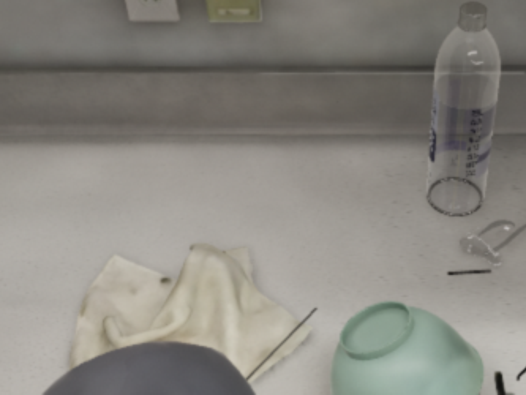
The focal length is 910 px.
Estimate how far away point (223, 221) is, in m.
1.199
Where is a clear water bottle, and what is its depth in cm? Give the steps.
Location: (476, 79)
Edge pixels: (431, 116), (494, 122)
Size in the image = √((494 - 431)² + (122 - 116)²) = 63 px
Physical size ≈ 7.6 cm
Depth = focal length · physical size / size in the image = 910 · 7.6 / 63 = 109.8 cm
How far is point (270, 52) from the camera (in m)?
1.270
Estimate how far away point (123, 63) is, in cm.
128.8
